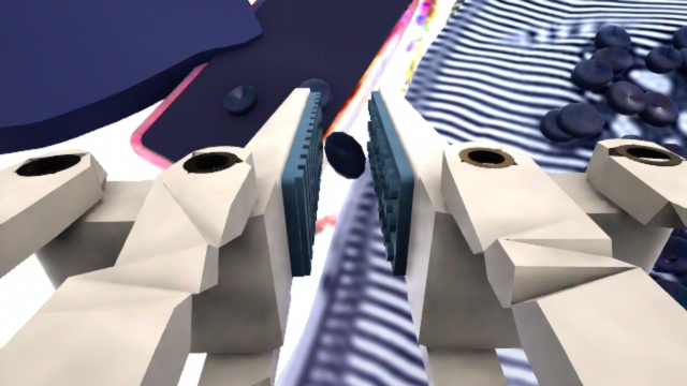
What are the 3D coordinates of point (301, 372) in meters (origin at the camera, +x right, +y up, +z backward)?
(-0.013, -0.055, -0.106)

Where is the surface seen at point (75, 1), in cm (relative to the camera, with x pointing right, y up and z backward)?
(-11.7, 8.3, -15.2)

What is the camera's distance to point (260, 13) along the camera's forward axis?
166 millimetres

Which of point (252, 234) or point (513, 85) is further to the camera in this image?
point (513, 85)

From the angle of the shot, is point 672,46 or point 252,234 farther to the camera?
point 672,46

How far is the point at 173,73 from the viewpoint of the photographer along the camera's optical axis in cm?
15.2

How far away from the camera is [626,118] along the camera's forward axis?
136mm

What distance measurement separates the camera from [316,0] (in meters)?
0.169

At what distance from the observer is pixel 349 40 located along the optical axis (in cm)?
15.9

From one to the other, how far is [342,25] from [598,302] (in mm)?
166

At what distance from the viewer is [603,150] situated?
0.042 metres

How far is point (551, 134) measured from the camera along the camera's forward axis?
13.3 cm

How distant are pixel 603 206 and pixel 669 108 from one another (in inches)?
5.42

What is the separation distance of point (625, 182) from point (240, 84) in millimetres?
142

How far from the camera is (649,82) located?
0.462 ft

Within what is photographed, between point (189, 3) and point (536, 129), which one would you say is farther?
point (189, 3)

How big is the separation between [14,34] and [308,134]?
159 mm

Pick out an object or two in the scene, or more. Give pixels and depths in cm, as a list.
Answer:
- black button (348, 156): 10.3 cm
